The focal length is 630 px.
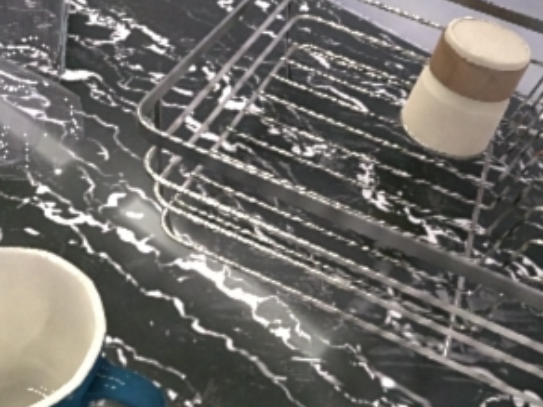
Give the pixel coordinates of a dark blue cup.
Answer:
[21,346]

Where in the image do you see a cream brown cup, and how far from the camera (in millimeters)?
(490, 60), 454 millimeters

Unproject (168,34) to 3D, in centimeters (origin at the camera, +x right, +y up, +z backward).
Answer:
(-10.2, 16.6, -61.2)

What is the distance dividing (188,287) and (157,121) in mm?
111

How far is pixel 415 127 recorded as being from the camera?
1.674ft

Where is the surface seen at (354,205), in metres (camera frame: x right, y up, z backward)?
(0.064, -0.001, -0.494)

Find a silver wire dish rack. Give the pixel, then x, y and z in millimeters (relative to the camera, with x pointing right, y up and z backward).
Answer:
(395, 238), at (61, -17, -312)

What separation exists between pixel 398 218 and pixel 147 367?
0.763 feet

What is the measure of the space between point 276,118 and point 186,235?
0.164m

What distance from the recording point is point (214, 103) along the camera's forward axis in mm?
550

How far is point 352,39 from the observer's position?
67.6cm

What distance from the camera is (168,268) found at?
1.354ft

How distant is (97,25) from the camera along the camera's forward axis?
599 millimetres

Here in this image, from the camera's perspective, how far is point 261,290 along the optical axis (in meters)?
0.416

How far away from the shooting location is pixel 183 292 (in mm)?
402

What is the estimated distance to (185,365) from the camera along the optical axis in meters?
0.366
